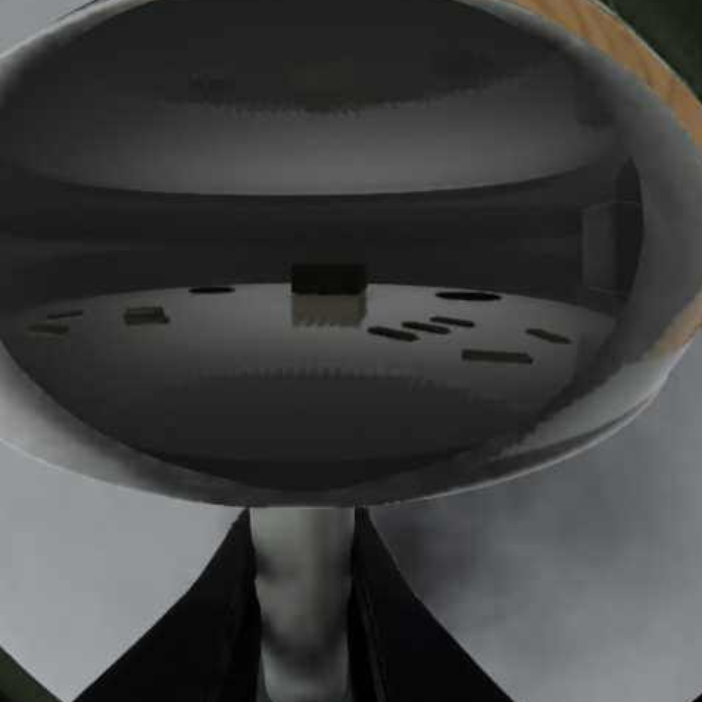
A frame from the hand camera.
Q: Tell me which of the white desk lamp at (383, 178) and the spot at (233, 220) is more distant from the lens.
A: the spot at (233, 220)
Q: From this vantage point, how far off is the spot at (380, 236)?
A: ~0.124 meters
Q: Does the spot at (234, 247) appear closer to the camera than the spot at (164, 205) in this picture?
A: no
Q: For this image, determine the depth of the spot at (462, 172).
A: ~0.079 meters
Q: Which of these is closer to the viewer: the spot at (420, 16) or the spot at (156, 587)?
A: the spot at (420, 16)
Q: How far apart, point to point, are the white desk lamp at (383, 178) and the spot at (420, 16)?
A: ~0.069 meters
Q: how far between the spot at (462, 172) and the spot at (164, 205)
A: ~0.078 meters
